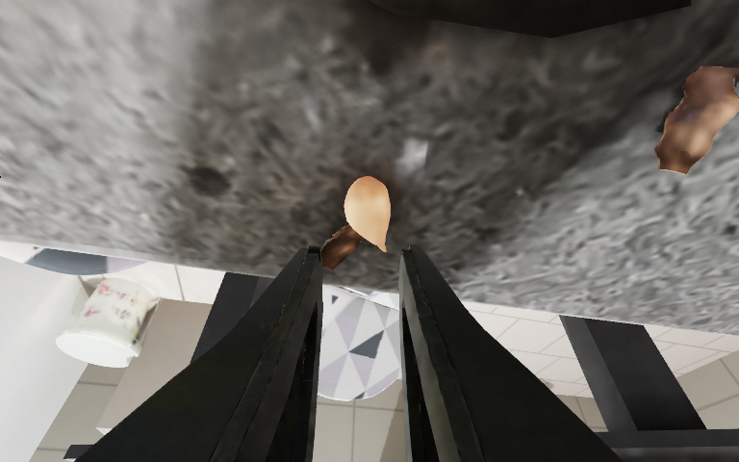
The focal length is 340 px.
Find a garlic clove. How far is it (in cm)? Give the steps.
Location: (363, 198)
Opposite edges: (345, 214), (390, 214)
Apparent size = 390 − 345 = 45 px
Actual size ≈ 1.4 cm
Distance from the camera = focal length × actual size ÷ apparent size = 340 × 1.4 ÷ 45 = 10.6 cm
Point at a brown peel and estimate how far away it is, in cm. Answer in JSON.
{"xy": [710, 106], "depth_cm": 8.5}
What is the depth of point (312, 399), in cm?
7.7
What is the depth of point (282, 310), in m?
0.061
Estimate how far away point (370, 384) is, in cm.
73.8
